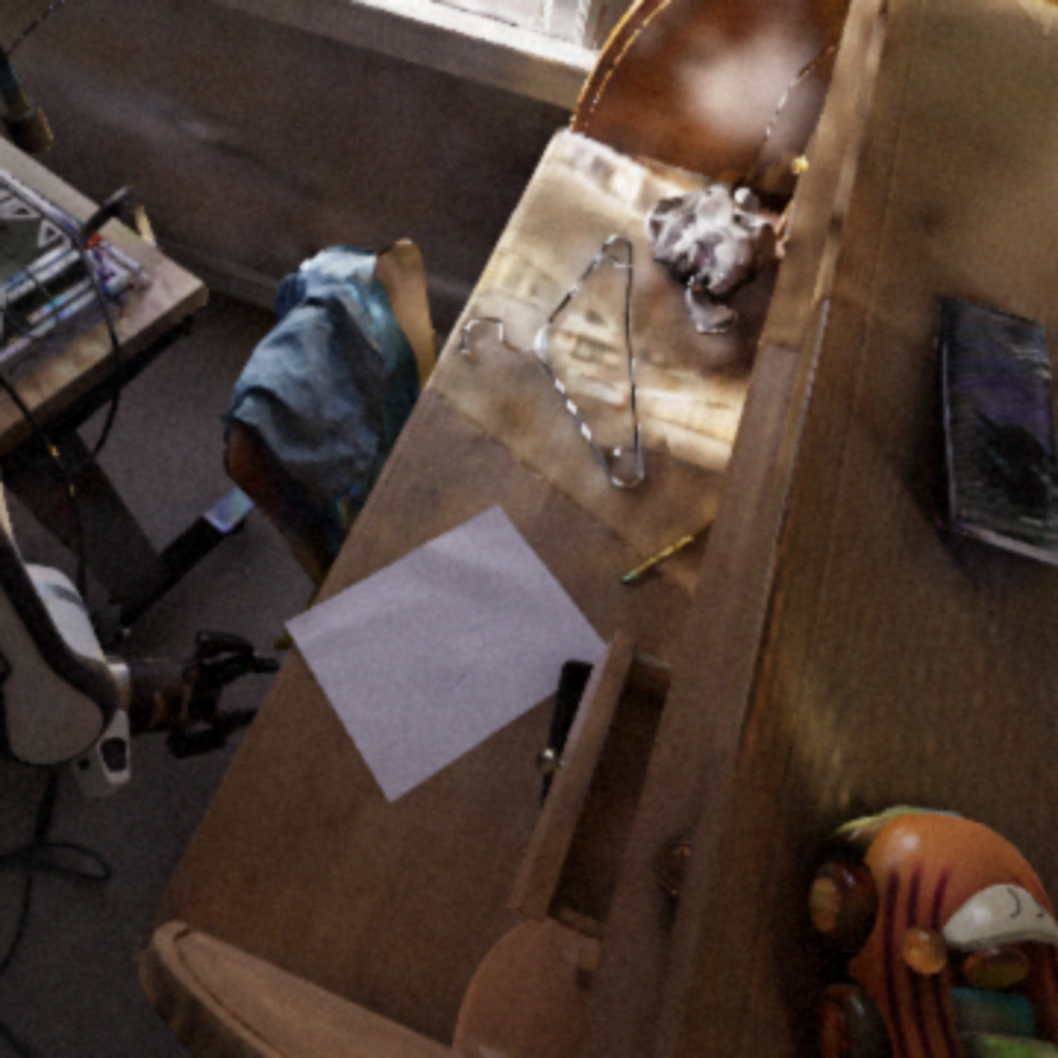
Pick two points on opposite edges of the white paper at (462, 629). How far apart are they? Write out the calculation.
True span ≈ 27.7 cm
Opposite edges: (338, 713), (549, 572)
Span in the image = √((549 − 338)² + (713 − 572)²) = 254 px
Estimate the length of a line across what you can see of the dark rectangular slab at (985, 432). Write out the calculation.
True span ≈ 6.7 cm
Opposite edges: (932, 432), (1055, 432)
Span in the image = 1055 − 932 = 123 px
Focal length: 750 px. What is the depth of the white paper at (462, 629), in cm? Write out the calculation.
Depth = focal length × true span ÷ span in the image = 750 × 27.7 ÷ 254 = 81.8 cm
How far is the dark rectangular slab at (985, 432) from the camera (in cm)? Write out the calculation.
Depth = focal length × true span ÷ span in the image = 750 × 6.7 ÷ 123 = 40.9 cm
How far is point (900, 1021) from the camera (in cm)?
27.0
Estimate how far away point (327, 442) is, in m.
0.940
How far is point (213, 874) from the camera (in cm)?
69.6
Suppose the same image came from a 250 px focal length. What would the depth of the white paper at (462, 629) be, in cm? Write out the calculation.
Depth = focal length × true span ÷ span in the image = 250 × 27.7 ÷ 254 = 27.3 cm
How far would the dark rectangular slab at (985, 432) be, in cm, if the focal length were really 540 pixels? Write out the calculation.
Depth = focal length × true span ÷ span in the image = 540 × 6.7 ÷ 123 = 29.4 cm
